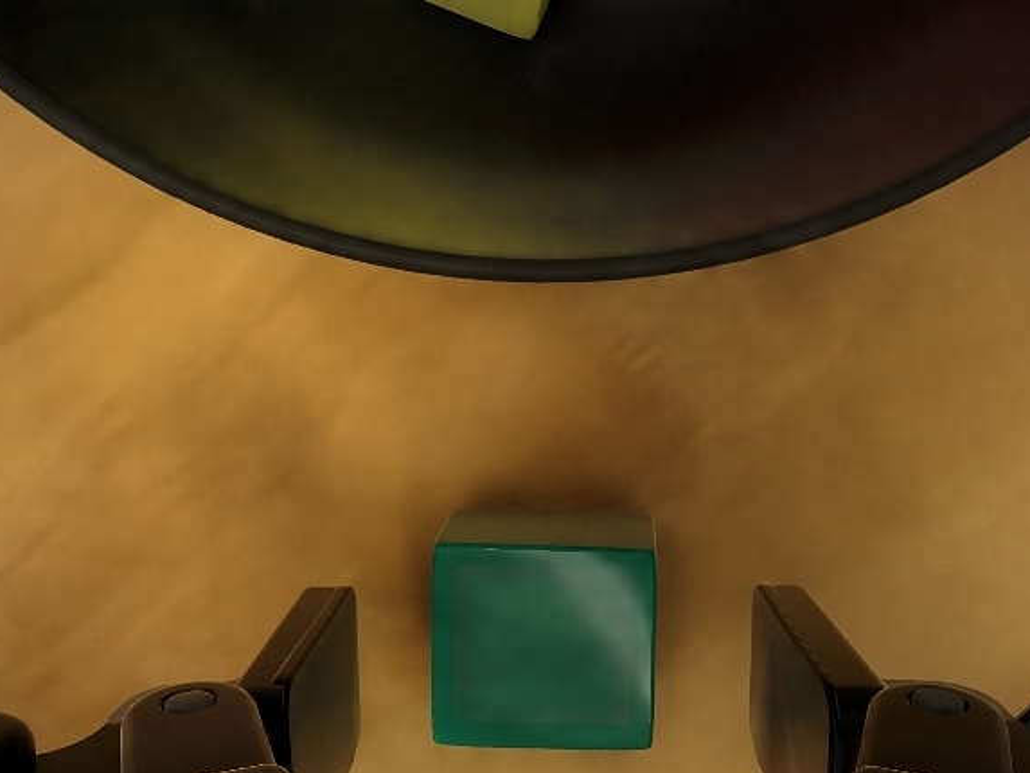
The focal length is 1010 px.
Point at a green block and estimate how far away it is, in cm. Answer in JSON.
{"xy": [570, 583], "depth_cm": 15.0}
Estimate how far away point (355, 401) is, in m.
0.169
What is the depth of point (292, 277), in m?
0.166
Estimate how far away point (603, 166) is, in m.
0.142
